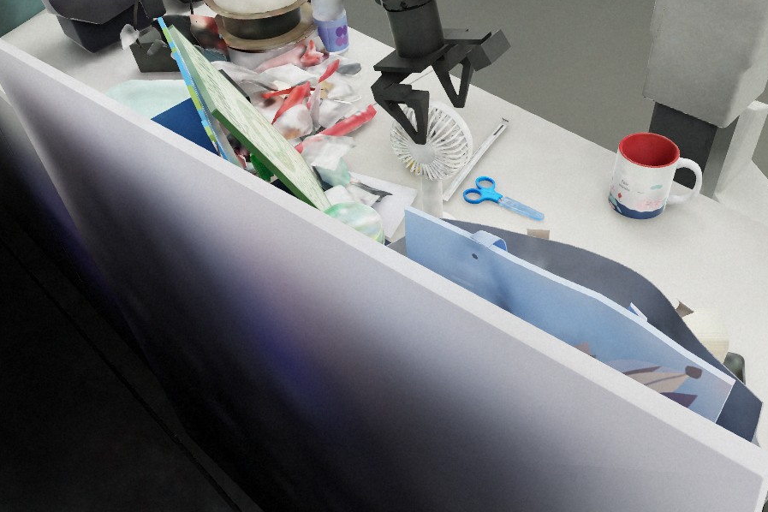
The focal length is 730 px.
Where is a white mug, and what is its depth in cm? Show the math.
Location: (636, 154)
Opposite edges: (614, 169), (700, 188)
Size in the image = sqrt((700 - 614)^2 + (188 - 169)^2) = 88 px
Physical size ≈ 12.0 cm
Depth = focal length * physical size / size in the image = 730 * 12.0 / 88 = 99.5 cm
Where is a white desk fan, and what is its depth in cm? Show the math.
Location: (444, 150)
Opposite edges: (415, 172), (472, 144)
Size in the image = sqrt((472 - 415)^2 + (172 - 144)^2) = 64 px
Physical size ≈ 8.5 cm
Depth = focal length * physical size / size in the image = 730 * 8.5 / 64 = 97.0 cm
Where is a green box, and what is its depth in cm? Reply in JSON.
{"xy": [236, 121], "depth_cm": 82.6}
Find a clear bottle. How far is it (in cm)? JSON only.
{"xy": [332, 0], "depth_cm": 132.9}
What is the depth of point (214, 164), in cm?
71.3
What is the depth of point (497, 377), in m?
0.53
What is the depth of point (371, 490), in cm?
92.0
